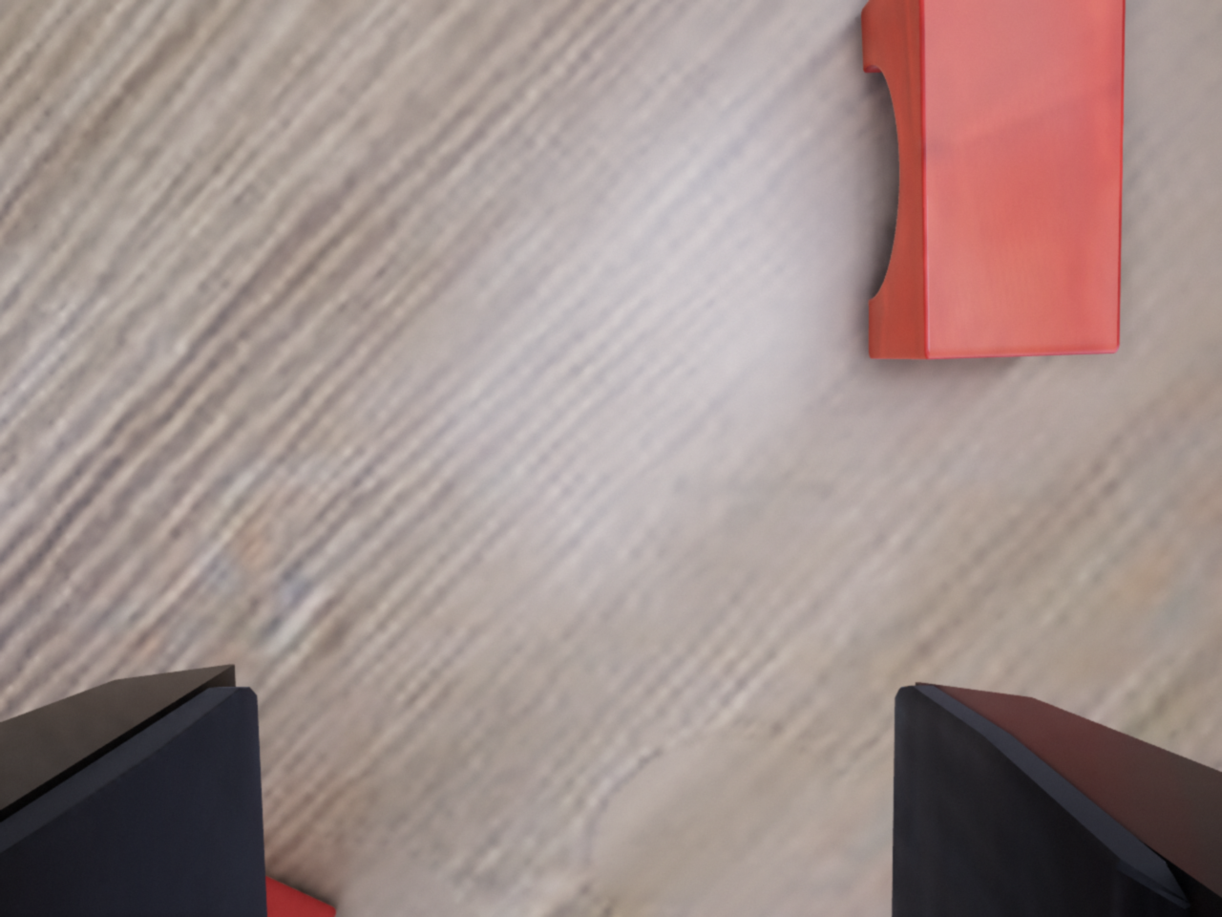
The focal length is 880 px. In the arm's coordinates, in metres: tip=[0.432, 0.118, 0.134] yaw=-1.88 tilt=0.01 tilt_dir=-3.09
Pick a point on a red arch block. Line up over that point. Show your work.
Red arch block: at (1001, 120)
Where the gripper would land: (597, 556)
Gap right in the picture ≈ 0.059 m
Gap up in the picture ≈ 0.071 m
Picture right, in the arm's axes = (cos(yaw), sin(yaw)) = (cos(-1.88), sin(-1.88)) = (-0.304, -0.953)
Picture up, in the arm's axes = (-sin(yaw), cos(yaw)) = (0.953, -0.304)
Move = gap right * picture right + gap up * picture up = 0.059 * (-0.304, -0.953) + 0.071 * (0.953, -0.304) = (0.050, -0.078) m
Target = tip + move = (0.432, 0.118) + (0.050, -0.078) = (0.482, 0.040) m
Length of the move = sqrt(0.050^2 + (-0.078)^2) = 0.093 m
Lined up to begin with (within 0.02 m)? 0.093 >= 0.02, so no
